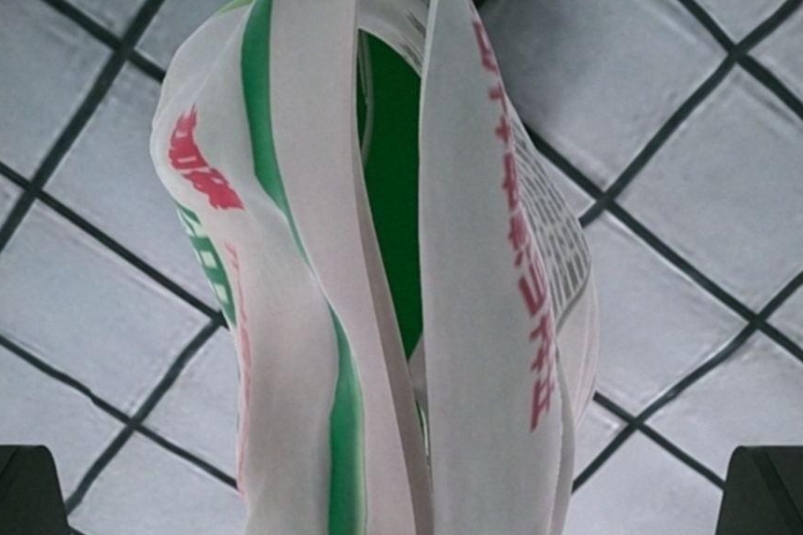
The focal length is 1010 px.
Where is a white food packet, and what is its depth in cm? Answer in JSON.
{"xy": [324, 264], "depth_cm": 8.4}
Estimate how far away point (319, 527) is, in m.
0.11
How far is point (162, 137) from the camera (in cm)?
11.7
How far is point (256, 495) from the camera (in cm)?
12.4
